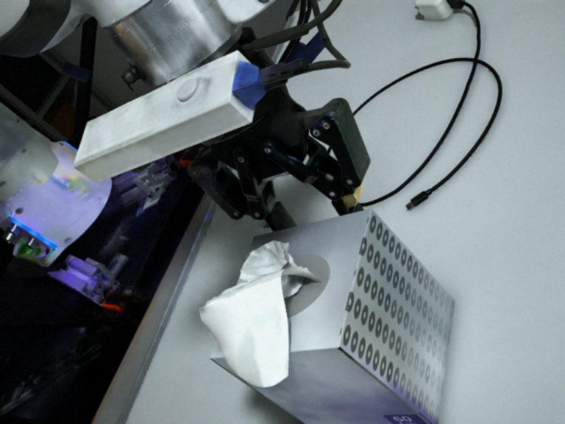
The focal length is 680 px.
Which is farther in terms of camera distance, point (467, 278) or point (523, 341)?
point (467, 278)

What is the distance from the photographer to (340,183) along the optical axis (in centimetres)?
48.9

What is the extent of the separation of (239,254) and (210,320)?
0.338m

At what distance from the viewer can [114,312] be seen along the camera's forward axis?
91.8cm

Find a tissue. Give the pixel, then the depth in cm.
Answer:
(263,347), 43.3 cm

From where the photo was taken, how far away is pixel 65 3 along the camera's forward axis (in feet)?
1.374

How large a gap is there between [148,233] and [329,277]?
58.2 cm

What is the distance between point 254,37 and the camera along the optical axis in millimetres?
454

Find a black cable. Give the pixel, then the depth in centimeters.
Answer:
[419, 196], 63.9 centimeters

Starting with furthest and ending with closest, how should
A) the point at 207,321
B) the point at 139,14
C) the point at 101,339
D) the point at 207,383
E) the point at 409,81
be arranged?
the point at 101,339, the point at 409,81, the point at 207,383, the point at 207,321, the point at 139,14

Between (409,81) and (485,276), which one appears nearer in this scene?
(485,276)

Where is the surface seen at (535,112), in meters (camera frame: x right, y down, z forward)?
(0.230, -0.091, 0.618)

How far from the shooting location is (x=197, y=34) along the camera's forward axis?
0.416 m

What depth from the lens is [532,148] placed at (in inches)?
23.38

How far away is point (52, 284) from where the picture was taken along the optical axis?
1100mm

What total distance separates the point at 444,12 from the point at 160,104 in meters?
0.507

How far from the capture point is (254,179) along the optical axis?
506 mm

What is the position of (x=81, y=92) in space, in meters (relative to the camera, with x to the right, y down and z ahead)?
(-0.411, -0.244, 1.393)
